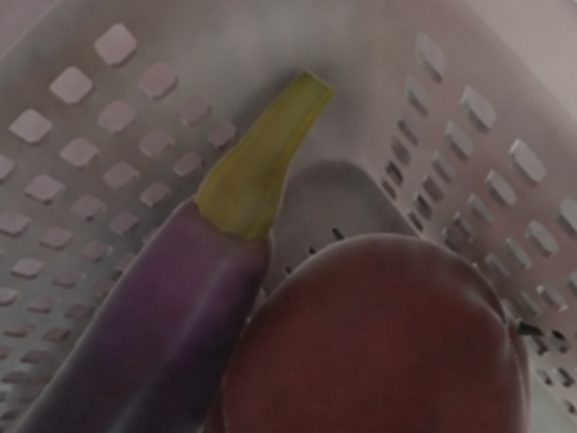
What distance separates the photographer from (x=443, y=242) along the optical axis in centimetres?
14.1

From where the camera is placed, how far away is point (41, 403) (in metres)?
0.14

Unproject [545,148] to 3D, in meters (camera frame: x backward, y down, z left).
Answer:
(-0.073, -0.009, -0.033)

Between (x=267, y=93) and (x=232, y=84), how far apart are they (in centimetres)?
1.1

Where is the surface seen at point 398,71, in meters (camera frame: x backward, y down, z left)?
(-0.099, -0.024, -0.018)

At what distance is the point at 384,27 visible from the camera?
0.302ft

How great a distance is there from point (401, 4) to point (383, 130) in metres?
0.05

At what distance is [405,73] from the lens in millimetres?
97

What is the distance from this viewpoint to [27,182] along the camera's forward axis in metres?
0.11

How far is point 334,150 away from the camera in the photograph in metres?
0.16

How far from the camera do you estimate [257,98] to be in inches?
5.21

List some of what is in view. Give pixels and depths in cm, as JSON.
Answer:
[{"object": "purple eggplant", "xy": [203, 267], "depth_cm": 12.3}, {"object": "dark red round fruit", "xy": [416, 358], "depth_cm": 10.4}]

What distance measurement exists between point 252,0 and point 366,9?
0.02 meters

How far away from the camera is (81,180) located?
0.12 metres
